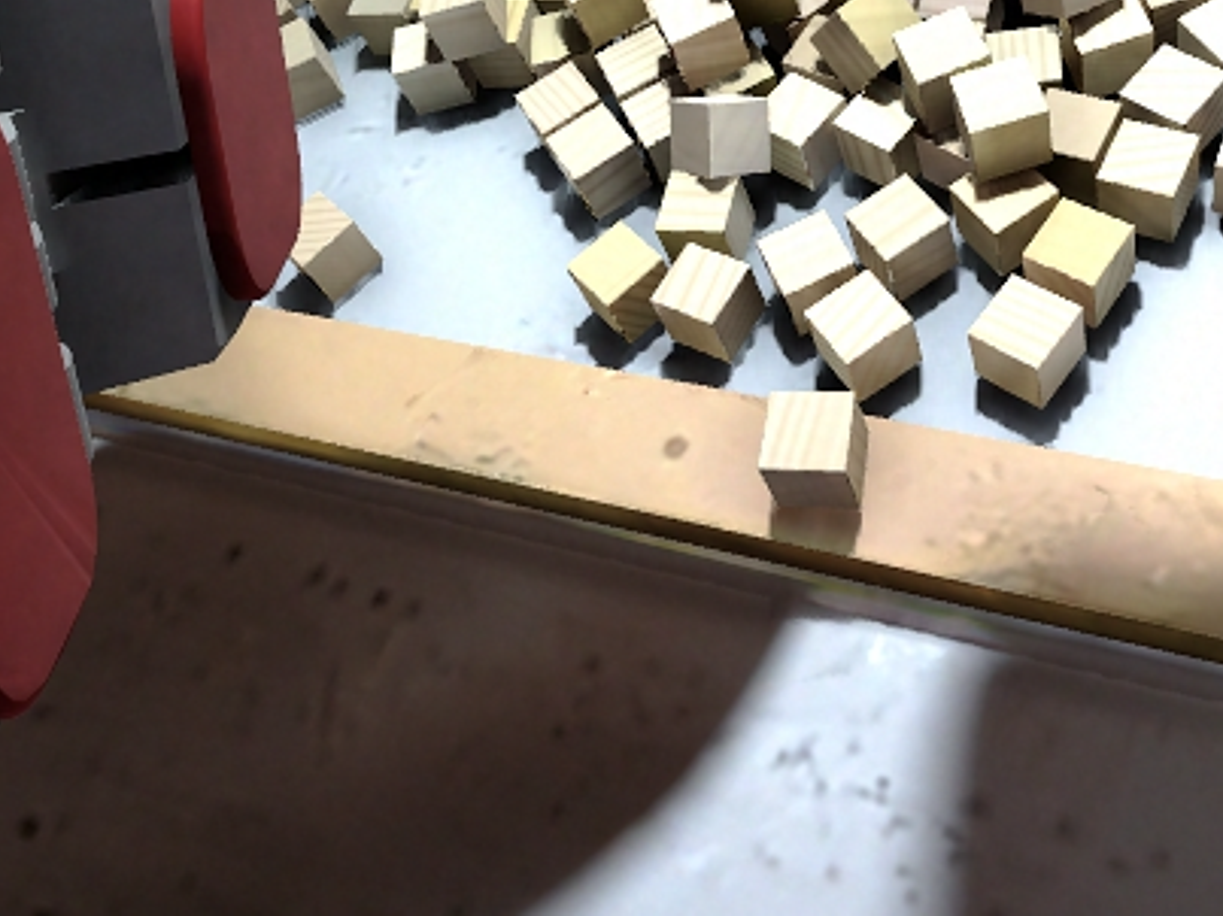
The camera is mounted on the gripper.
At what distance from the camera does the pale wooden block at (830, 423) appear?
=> About 153 millimetres
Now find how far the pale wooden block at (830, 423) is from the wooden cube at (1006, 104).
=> About 47 millimetres
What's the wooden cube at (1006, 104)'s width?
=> About 11 millimetres
